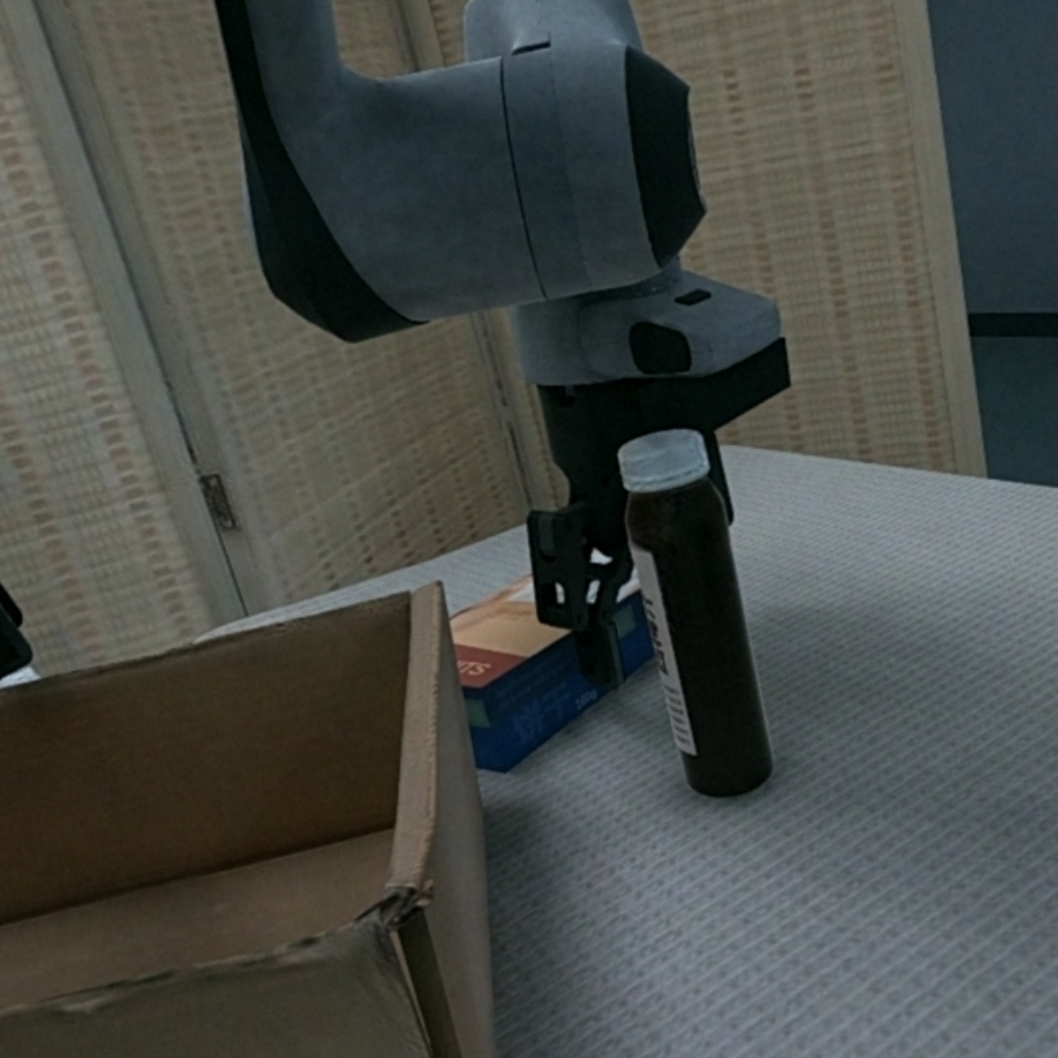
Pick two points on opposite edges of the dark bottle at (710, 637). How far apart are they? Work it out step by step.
True span ~ 4.1 cm
Edges: (654, 649), (748, 630)
Span in the image = sqrt((748 - 654)**2 + (649 - 630)**2) = 96 px
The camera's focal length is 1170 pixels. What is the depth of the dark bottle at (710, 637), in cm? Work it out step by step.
Distance from the camera = focal length * true span / span in the image = 1170 * 4.1 / 96 = 50.0 cm
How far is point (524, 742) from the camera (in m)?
0.597
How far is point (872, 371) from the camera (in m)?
1.182
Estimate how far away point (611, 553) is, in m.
0.604
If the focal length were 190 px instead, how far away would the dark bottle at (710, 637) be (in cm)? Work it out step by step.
Distance from the camera = focal length * true span / span in the image = 190 * 4.1 / 96 = 8.1 cm
